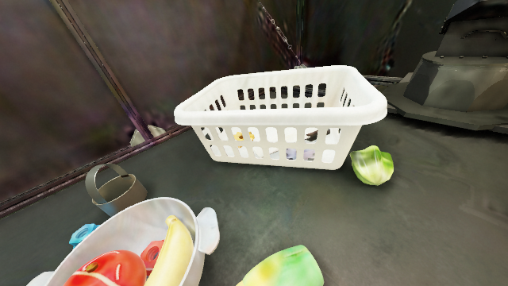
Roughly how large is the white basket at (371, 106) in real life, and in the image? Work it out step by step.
Physical size ≈ 23.6 cm
Edges: (194, 130), (387, 112)
Apparent size = √((387 - 194)² + (130 - 112)²) = 194 px
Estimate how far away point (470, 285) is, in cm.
12.6
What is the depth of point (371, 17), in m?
0.431
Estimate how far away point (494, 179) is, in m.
0.192
